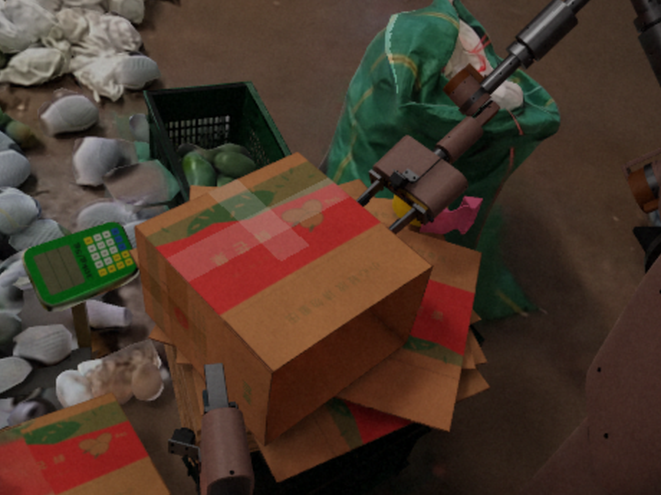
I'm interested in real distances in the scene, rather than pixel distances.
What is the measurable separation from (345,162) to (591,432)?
1.197 metres

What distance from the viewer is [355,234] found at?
3.366 ft

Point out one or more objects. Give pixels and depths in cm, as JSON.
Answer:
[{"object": "green digital scale", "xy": [96, 261], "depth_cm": 168.3}]

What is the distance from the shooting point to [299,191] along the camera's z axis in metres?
1.075

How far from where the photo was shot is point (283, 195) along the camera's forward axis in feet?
3.490

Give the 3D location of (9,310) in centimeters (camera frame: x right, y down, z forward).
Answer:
(-82.8, 16.4, 183.6)

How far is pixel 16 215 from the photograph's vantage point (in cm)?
198.5

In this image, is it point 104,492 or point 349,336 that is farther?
point 104,492

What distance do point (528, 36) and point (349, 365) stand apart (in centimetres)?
62.7

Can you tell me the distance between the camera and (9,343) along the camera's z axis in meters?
1.811

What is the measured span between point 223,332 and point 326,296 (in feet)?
0.473

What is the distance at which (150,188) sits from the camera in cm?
207.3

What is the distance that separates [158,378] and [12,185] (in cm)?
86.1

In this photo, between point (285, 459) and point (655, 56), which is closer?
point (285, 459)

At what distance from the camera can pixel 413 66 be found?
64.64 inches

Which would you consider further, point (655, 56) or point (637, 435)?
point (655, 56)

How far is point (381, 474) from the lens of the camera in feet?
5.715

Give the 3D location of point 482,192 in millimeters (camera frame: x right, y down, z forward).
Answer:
(401, -144, 1832)
